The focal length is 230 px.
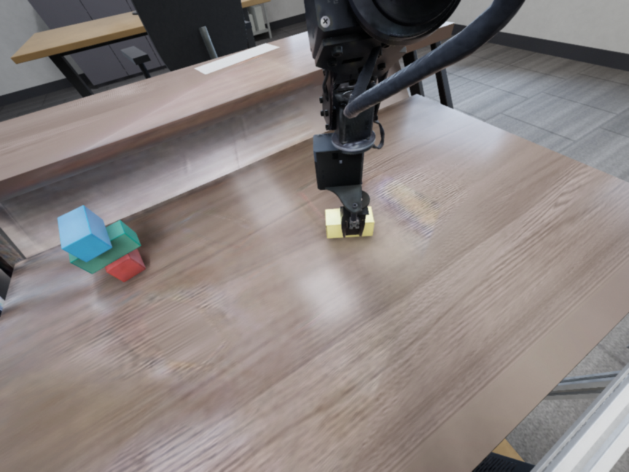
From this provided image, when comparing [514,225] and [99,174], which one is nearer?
[514,225]

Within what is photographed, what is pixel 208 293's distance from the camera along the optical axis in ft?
0.924

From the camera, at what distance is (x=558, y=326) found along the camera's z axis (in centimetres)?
22.2

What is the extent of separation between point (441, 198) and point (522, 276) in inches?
5.34

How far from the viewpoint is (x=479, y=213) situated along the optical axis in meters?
0.311

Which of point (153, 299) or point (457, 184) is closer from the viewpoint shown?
point (153, 299)

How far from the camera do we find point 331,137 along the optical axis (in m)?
0.217

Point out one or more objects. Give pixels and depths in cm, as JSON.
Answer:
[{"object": "blue cuboid", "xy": [82, 223], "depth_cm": 25.2}, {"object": "red cuboid", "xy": [134, 259], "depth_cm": 29.7}]

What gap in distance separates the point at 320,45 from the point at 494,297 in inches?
11.01

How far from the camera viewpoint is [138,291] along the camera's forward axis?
294 mm

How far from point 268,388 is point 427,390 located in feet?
0.471

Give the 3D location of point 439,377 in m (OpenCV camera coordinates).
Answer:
(0.113, 0.128, 0.208)

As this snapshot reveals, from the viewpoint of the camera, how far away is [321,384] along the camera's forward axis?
21.4 centimetres

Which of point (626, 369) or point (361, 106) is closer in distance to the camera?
point (361, 106)

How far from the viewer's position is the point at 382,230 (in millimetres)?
311

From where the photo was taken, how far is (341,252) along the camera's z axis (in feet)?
0.975

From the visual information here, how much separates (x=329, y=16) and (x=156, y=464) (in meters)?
0.327

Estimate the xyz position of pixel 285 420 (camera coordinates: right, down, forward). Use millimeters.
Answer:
(-26, 161, 201)
